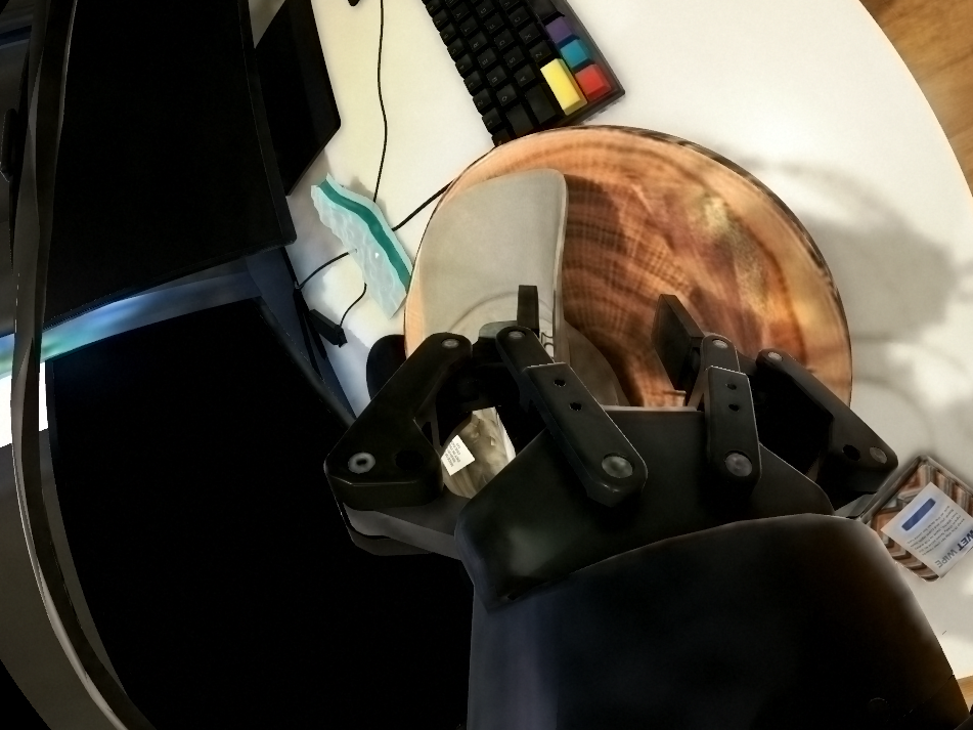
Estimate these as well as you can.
**From where the fingers are now, what move reaches the surface at column 611, row 204? Give all three directions. Report lengths in centimeters. Positive means right and down and forward.**
(+1.9, -2.6, +7.5)

**To point directly at the surface at column 850, row 6, which way does the arm need to shift in the wrist camera view, upward or downward?**
up

**How would you describe where the surface at column 397, row 36 is, relative to the fingers, on all three gripper axes? Report lengths in centimeters. Positive means right and down and forward.**
(-16.1, -16.8, +31.0)

**Need to know: does aligning with the pale aqua packet at column 385, row 250 require a leftward move of the jaws?**
yes

**Estimate how far the surface at column 850, row 6 sits to the left or right of the gripper tips. Report lengths in centimeters. Use signs: + is right.**
+16.8

**tcp to the pale aqua packet at column 385, row 250 along the approach axis, how far
Report lengths in centimeters.**
27.6

